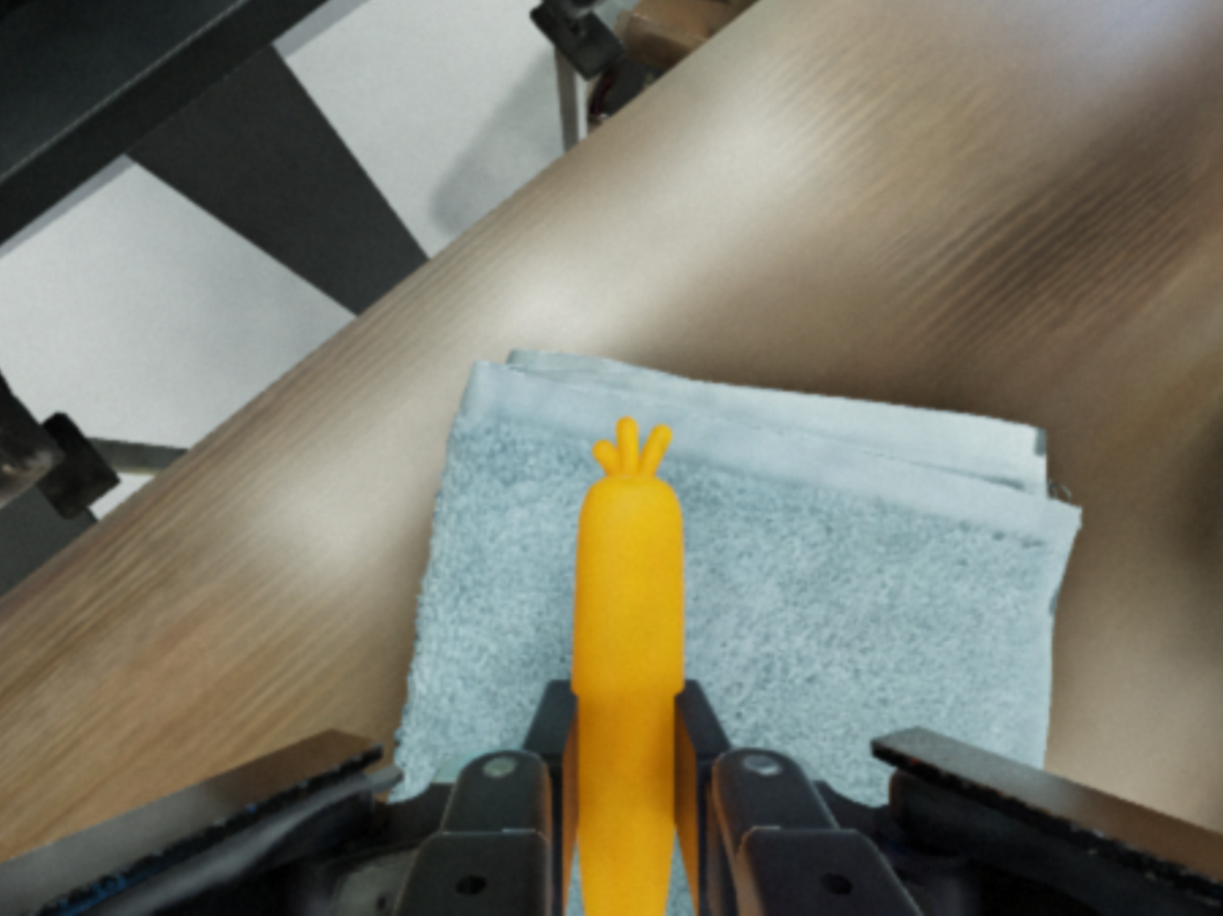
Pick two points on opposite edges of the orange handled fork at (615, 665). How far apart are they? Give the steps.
Actual size ≈ 2.1 cm
Endpoints: (570, 665), (684, 665)
Size in pixels = 684 - 570 = 114 px
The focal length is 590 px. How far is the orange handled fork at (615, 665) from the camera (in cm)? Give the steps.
Depth = focal length * actual size / size in pixels = 590 * 2.1 / 114 = 10.9 cm
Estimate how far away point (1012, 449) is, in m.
0.17
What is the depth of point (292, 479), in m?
0.18
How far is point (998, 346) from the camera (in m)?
0.19
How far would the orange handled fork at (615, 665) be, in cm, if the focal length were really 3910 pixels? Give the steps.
Depth = focal length * actual size / size in pixels = 3910 * 2.1 / 114 = 72.0 cm
